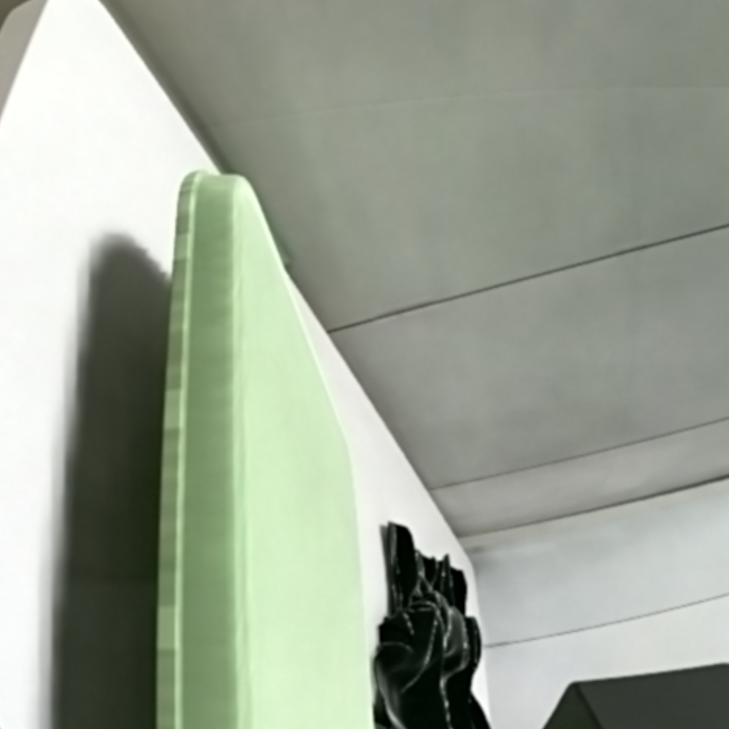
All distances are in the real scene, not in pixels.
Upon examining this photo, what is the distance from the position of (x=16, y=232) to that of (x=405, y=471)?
1.893ft

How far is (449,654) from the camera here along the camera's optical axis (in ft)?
1.941

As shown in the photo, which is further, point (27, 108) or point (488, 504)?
point (488, 504)

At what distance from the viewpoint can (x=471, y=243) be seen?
0.469m

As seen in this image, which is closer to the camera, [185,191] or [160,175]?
[185,191]

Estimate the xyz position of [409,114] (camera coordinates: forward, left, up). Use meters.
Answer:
(0.372, -0.028, 0.141)

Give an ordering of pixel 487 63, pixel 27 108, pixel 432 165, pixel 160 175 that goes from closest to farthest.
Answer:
1. pixel 27 108
2. pixel 160 175
3. pixel 487 63
4. pixel 432 165

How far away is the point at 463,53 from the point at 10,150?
0.249 m

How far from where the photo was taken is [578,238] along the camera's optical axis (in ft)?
1.560

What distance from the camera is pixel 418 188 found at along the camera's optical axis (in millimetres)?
421

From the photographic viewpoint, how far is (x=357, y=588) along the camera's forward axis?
0.344 meters

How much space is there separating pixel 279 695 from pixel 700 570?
1176 millimetres

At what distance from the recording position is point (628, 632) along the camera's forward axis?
1.097m

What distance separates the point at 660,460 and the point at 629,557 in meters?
0.290

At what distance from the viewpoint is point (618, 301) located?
546 mm

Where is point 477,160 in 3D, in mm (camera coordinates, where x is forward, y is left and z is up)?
(406, -72, 125)

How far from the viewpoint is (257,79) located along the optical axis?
0.337 m
